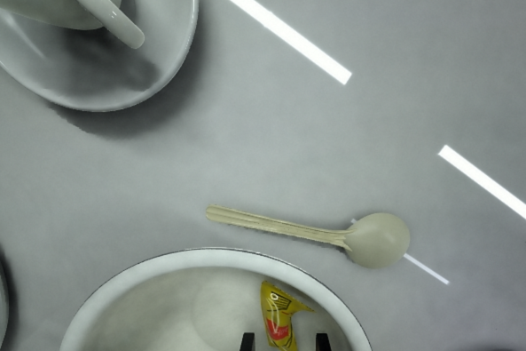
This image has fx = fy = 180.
Operator: what in-plane offset gets the end effector aligned with the yellow packet in the wrist cam view
Robot: 0.006 meters left, 0.016 meters up.
Operator: What's the along-axis gap between the gripper tips and the cream plastic spoon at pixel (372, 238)?
Robot: 0.022 meters.
Operator: Teleop check — nudging the hand 0.03 meters forward, would it still be short of the yellow packet? (Y/N)
Robot: N.
Operator: To line the hand up with the cream plastic spoon, how far left or right, and how far up or down?
Robot: 0.060 meters right, 0.059 meters up.
Operator: How far does the arm still need to advance before the fingertips are even with the spot at pixel (434, 313)?
Robot: 0.031 meters.
